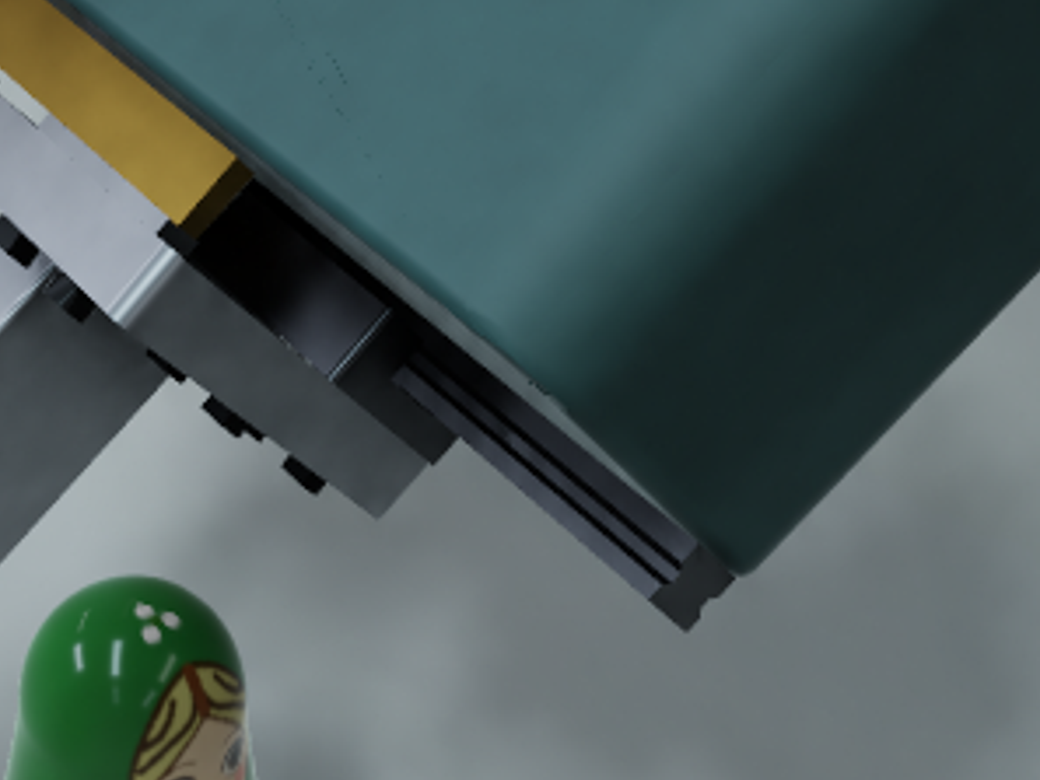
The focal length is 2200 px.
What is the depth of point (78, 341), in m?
0.17
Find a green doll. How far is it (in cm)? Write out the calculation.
Pixel: (145, 676)
Opposite edges: (7, 767), (255, 767)
Apparent size = 255 − 7 = 248 px
Real size ≈ 2.8 cm
Depth = focal length × real size ÷ apparent size = 2200 × 2.8 ÷ 248 = 24.8 cm
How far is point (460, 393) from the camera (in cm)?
16.0
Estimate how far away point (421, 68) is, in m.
0.13
